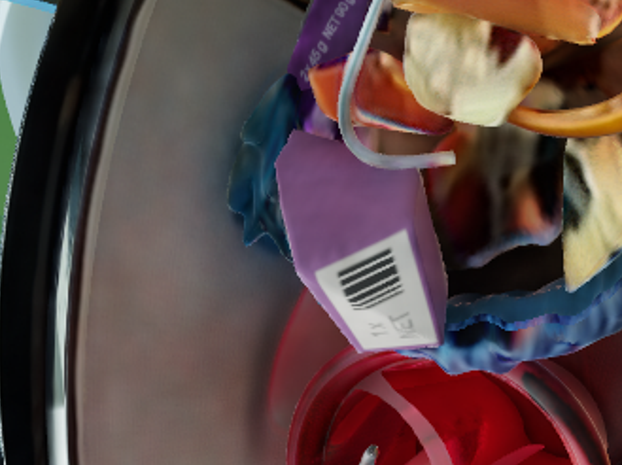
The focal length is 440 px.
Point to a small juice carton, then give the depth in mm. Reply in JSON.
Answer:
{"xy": [373, 259], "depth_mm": 113}

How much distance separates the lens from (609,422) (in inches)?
7.87

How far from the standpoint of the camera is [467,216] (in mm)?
131

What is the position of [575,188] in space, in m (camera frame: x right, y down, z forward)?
(0.070, -0.013, 0.103)

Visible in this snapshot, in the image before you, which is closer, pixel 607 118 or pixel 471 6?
pixel 607 118

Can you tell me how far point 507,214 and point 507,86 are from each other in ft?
0.15

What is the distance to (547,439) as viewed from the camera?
0.729 ft

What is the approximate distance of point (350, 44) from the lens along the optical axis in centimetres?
16.5

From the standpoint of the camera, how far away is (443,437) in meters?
0.19

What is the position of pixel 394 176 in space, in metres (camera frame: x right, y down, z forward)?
(0.024, -0.016, 0.126)

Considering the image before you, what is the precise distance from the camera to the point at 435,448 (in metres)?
0.18

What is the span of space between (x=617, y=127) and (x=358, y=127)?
0.289 ft

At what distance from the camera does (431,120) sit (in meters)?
0.13

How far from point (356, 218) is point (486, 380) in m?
0.20

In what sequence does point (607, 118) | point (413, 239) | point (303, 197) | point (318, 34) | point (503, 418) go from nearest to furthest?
point (607, 118) → point (413, 239) → point (303, 197) → point (318, 34) → point (503, 418)

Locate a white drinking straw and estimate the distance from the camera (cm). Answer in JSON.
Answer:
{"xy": [348, 133], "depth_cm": 13.9}

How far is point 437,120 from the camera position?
129mm

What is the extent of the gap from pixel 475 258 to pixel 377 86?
0.07 metres

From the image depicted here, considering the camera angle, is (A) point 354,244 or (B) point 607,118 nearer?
(B) point 607,118
